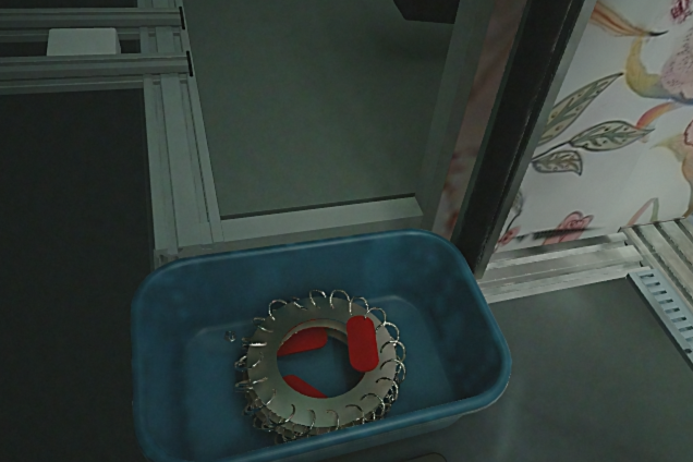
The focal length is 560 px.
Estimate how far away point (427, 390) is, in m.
0.448
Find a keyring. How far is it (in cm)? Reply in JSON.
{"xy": [362, 337], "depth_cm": 43.3}
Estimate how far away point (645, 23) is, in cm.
42.0
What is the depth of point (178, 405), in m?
0.402
